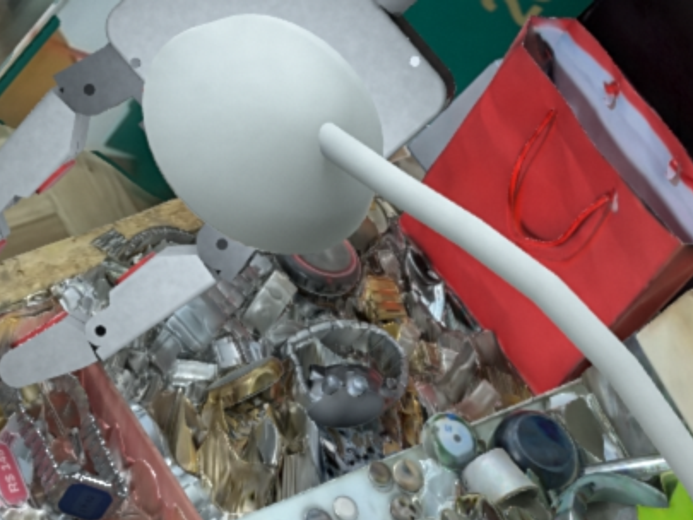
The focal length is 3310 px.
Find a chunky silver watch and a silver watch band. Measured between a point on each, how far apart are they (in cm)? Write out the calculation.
Chunky silver watch: at (329, 399), depth: about 188.6 cm
Silver watch band: at (67, 498), depth: about 180.5 cm
Gap across the image: about 15.8 cm
Depth gap = 188.6 - 180.5 = 8.1 cm
Distance = sqrt(gap across the image^2 + depth gap^2) = sqrt(15.8^2 + 8.1^2) = 17.8 cm
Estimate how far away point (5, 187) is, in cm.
166.0
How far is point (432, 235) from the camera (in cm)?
200.7
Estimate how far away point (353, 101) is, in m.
1.424
